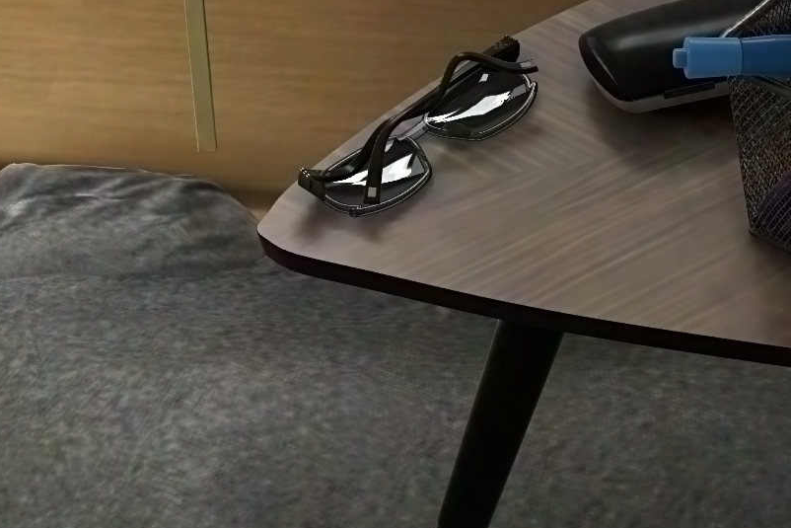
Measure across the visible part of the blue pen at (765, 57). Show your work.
Actual size ≈ 1.7 cm
Edge pixels: (765, 35), (765, 75)
Size in pixels = 75 − 35 = 40 px
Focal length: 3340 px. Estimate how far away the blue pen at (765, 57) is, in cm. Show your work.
Distance = focal length × actual size ÷ size in pixels = 3340 × 1.7 ÷ 40 = 141.9 cm
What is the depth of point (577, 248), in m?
1.512
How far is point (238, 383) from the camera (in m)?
2.145
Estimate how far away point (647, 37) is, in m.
1.570
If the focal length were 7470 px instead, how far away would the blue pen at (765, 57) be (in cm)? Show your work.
Distance = focal length × actual size ÷ size in pixels = 7470 × 1.7 ÷ 40 = 317.5 cm
